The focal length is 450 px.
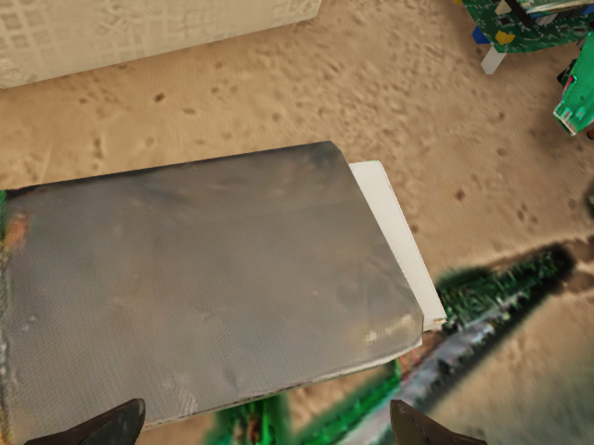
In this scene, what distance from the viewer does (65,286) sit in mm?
252

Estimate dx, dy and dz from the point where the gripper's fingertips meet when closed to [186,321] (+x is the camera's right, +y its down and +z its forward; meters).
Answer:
(-0.054, 0.003, 0.122)

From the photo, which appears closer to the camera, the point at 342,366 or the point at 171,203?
the point at 342,366

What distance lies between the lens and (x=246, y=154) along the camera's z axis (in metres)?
0.307

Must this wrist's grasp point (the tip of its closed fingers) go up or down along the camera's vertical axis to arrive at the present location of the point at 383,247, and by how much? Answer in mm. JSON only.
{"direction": "up", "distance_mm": 36}

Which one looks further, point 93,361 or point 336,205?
point 336,205

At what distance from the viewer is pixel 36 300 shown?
0.247 metres

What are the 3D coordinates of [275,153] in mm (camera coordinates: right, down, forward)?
(-15, -48, 310)

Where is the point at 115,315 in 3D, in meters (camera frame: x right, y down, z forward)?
(-0.100, 0.051, 0.249)

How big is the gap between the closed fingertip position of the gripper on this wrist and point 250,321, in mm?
129

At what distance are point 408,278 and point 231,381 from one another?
139mm

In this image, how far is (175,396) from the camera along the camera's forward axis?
236 millimetres

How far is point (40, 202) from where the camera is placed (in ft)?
0.890

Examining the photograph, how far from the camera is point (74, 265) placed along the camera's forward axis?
10.15 inches

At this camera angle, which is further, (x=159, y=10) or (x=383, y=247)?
(x=159, y=10)

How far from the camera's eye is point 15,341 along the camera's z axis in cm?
23.6

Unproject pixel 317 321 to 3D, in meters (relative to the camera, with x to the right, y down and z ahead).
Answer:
(0.012, 0.058, 0.264)

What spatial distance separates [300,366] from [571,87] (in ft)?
1.123

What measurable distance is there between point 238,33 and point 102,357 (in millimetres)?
310

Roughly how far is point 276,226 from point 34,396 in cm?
15.7

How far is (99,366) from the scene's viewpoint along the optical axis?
23.7 cm

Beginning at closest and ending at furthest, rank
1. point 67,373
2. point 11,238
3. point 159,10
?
point 67,373
point 11,238
point 159,10

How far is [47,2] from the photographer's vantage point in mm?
310

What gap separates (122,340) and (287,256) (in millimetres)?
104

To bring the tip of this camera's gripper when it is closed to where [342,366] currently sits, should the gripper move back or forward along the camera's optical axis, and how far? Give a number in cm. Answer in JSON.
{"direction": "forward", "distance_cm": 12.4}

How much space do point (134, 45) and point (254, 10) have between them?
0.110 m

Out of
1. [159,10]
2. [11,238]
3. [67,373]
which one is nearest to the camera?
[67,373]
